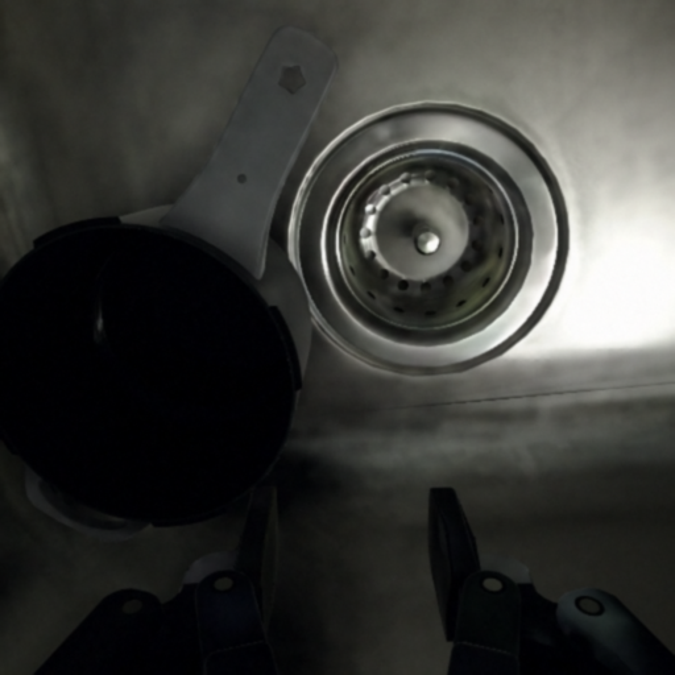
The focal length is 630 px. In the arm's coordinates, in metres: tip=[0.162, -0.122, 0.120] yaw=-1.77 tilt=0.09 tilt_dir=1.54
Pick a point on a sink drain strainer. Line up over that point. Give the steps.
Sink drain strainer: pixel (427, 220)
Going straight down, the gripper lands at: (368, 362)
Error right in the image ≈ 0.027 m
Error up in the image ≈ 0.060 m
Image right, in the arm's axes = (cos(yaw), sin(yaw)) = (cos(-1.77), sin(-1.77)) = (-0.198, -0.980)
Image up, in the arm's axes = (-sin(yaw), cos(yaw)) = (0.980, -0.198)
Move = error right × image right + error up × image up = 0.027 × (-0.198, -0.980) + 0.060 × (0.980, -0.198) = (0.053, -0.038) m
New position = tip + move = (0.162, -0.122) + (0.053, -0.038) = (0.215, -0.160) m
Length of the move = √(0.053² + (-0.038)²) = 0.065 m
Lined up already (within 0.02 m)? 0.065 ≥ 0.02, so no
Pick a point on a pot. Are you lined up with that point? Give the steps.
Pot: pixel (161, 389)
Going straight down, the gripper lands at: (368, 362)
Error right in the image ≈ -0.100 m
Error up in the image ≈ -0.016 m
Image right, in the arm's axes = (cos(yaw), sin(yaw)) = (cos(-1.77), sin(-1.77)) = (-0.198, -0.980)
Image up, in the arm's axes = (-sin(yaw), cos(yaw)) = (0.980, -0.198)
Move = error right × image right + error up × image up = -0.100 × (-0.198, -0.980) + (-0.016) × (0.980, -0.198) = (0.004, 0.101) m
New position = tip + move = (0.162, -0.122) + (0.004, 0.101) = (0.166, -0.021) m
Length of the move = √(0.004² + 0.101²) = 0.101 m
Lined up (within 0.02 m)? 0.101 ≥ 0.02, so no
